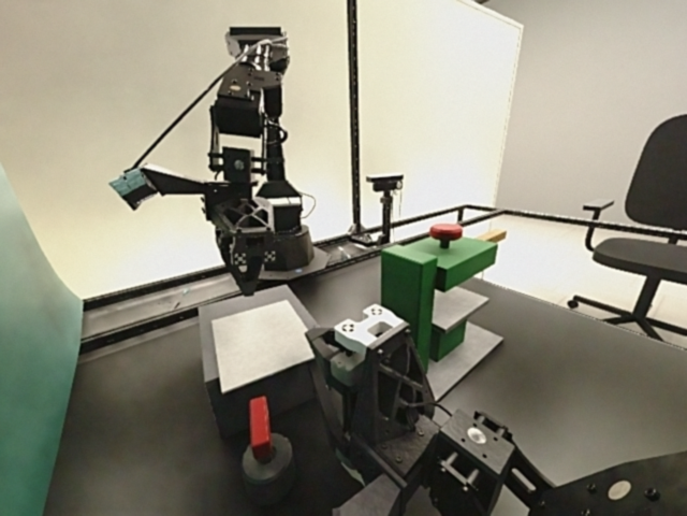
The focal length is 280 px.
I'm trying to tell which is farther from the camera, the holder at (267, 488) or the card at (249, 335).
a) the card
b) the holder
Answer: a
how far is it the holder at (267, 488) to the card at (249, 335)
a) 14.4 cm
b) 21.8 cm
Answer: a
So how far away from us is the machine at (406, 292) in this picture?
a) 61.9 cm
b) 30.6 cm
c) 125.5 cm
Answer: b
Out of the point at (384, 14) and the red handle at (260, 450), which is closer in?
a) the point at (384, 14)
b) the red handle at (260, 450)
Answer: b
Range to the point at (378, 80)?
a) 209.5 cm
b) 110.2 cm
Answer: b
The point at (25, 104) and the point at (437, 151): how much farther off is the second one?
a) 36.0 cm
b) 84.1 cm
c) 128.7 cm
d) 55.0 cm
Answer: b
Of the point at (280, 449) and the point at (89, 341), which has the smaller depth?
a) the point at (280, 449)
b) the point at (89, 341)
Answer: a
